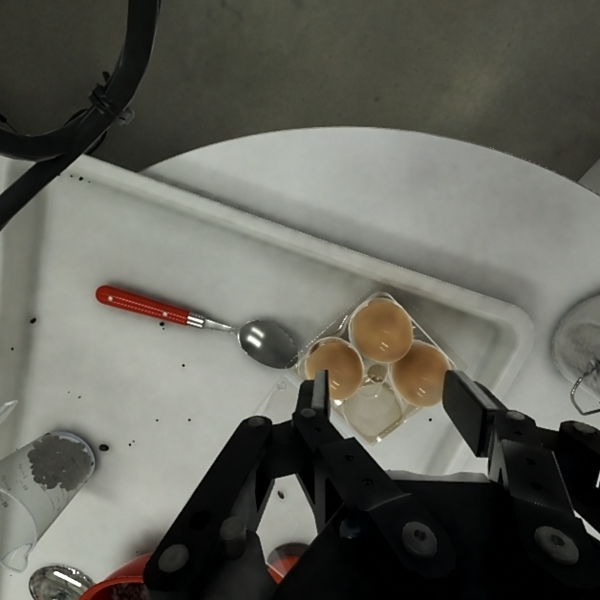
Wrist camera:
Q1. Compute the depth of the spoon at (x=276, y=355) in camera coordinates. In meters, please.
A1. approx. 0.282 m

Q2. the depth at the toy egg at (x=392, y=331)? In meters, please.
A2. approx. 0.214 m

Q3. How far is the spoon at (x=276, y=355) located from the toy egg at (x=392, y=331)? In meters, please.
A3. approx. 0.112 m

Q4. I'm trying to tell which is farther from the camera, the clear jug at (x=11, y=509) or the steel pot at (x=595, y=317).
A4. the clear jug

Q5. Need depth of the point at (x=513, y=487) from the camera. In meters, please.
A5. approx. 0.073 m

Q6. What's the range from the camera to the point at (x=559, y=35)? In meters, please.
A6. approx. 0.831 m

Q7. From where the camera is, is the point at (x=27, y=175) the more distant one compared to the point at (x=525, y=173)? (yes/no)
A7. no

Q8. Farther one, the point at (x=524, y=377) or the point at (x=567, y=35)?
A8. the point at (x=567, y=35)

